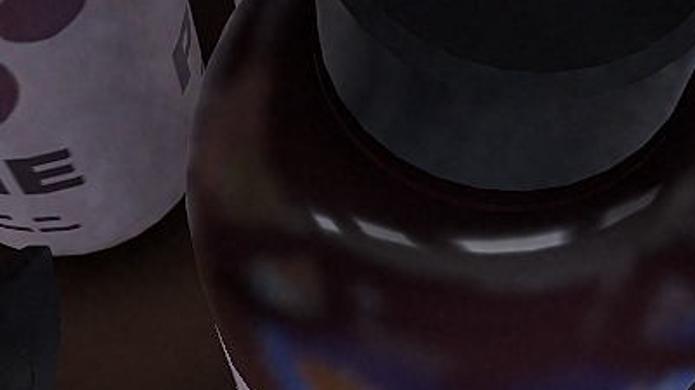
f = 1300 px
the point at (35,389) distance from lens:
6.0 in
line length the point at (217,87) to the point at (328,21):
1.2 in
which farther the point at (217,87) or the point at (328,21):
the point at (217,87)
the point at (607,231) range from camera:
4.5 in
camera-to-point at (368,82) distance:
4.0 in
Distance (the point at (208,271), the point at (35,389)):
1.3 in
